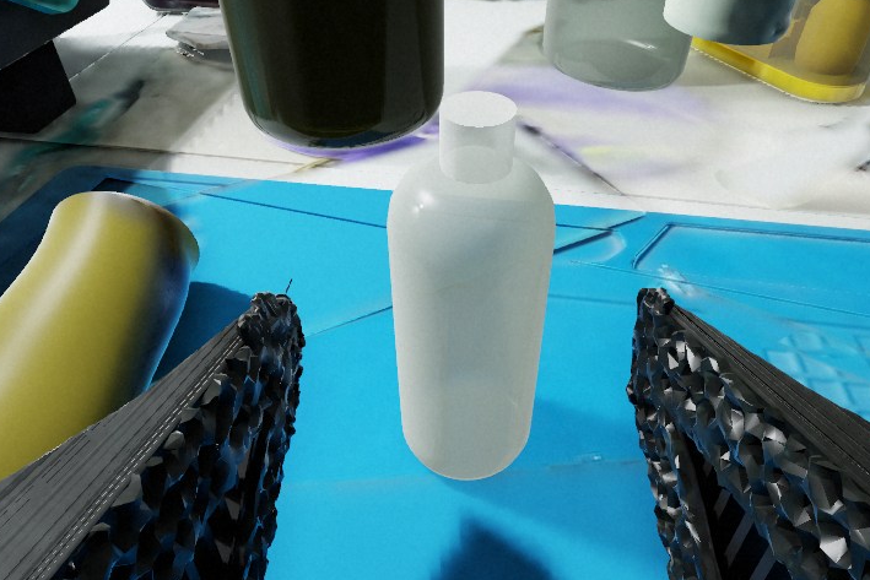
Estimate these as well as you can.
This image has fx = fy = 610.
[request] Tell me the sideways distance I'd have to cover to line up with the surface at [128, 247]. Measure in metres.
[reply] left by 0.074 meters
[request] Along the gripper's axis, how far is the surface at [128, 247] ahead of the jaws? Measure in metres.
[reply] 0.036 meters
